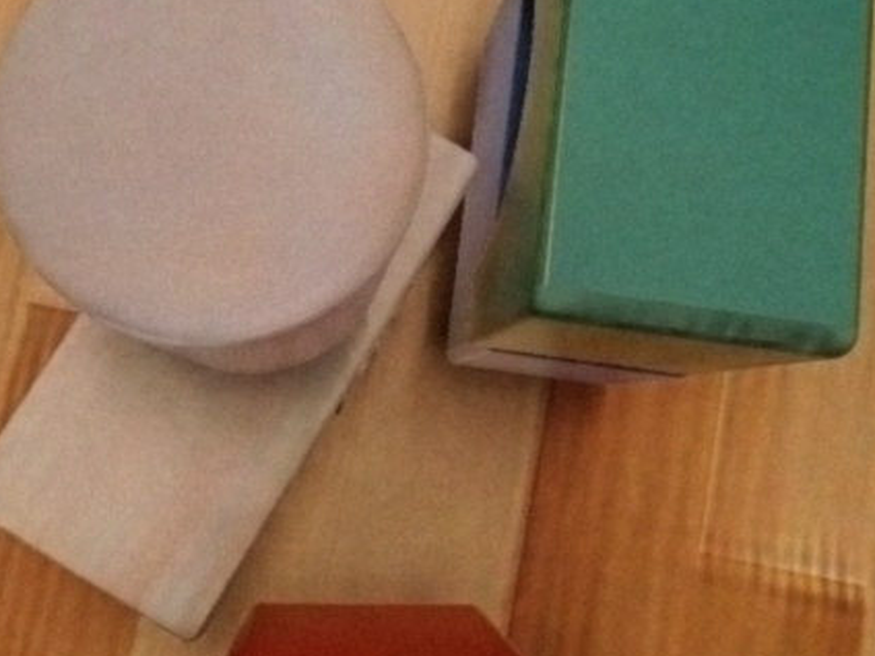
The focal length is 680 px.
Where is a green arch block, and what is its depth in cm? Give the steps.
Pixel: (735, 75)
Edge pixels: (532, 50), (870, 66)
Apparent span = √((870 − 532)² + (66 − 50)²) = 338 px
Physical span ≈ 3.1 cm
Distance = focal length × physical span ÷ apparent span = 680 × 3.1 ÷ 338 = 6.2 cm
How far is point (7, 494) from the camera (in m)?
0.069
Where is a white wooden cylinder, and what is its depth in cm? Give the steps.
Pixel: (273, 188)
Edge pixels: (8, 38), (406, 229)
Apparent span = √((406 − 8)² + (229 − 38)²) = 441 px
Physical span ≈ 2.8 cm
Distance = focal length × physical span ÷ apparent span = 680 × 2.8 ÷ 441 = 4.3 cm
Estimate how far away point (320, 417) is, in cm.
7.1
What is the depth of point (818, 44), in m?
0.063
